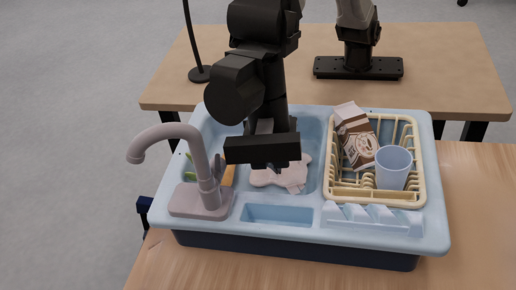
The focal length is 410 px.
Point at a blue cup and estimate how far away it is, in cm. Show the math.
Pixel: (390, 179)
Edge pixels: (375, 167), (410, 167)
Span in the image = 410 − 375 = 35 px
Actual span ≈ 4.4 cm
Distance from the camera = focal length × actual span / span in the image = 410 × 4.4 / 35 = 51.5 cm
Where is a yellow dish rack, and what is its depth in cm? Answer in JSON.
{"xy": [404, 199], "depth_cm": 55.9}
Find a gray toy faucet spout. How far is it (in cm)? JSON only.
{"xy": [197, 146], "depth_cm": 47.0}
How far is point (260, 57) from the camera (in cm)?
47.1
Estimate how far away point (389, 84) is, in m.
0.910
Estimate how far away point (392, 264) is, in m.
0.543
